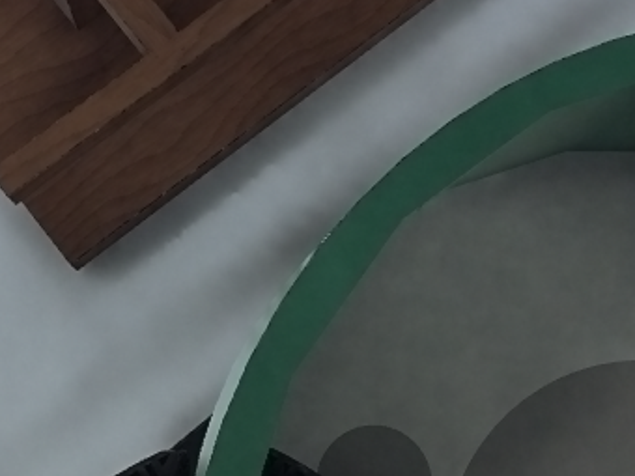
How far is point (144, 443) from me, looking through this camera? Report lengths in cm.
23.8 cm

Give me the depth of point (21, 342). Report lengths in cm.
23.9 cm

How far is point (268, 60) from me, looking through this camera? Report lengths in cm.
24.8 cm

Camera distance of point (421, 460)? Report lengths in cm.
17.3 cm

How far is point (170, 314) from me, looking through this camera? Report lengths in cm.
24.5 cm

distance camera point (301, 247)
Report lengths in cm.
25.2 cm

